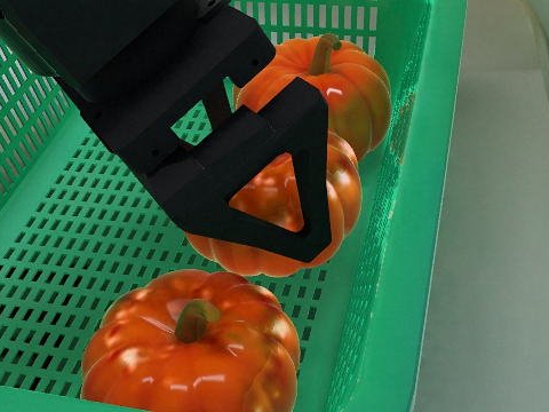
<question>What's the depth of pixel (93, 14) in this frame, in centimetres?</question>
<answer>approx. 24.5cm</answer>
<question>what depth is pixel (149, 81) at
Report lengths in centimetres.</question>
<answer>approx. 27.4cm</answer>
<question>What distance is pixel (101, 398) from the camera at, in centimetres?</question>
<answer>approx. 27.9cm</answer>
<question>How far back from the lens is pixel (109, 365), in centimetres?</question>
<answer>approx. 28.0cm</answer>
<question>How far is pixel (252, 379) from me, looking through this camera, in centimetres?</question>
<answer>approx. 27.5cm</answer>
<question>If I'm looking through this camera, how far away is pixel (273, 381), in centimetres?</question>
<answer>approx. 27.9cm</answer>
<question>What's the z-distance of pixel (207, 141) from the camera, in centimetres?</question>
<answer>approx. 27.4cm</answer>
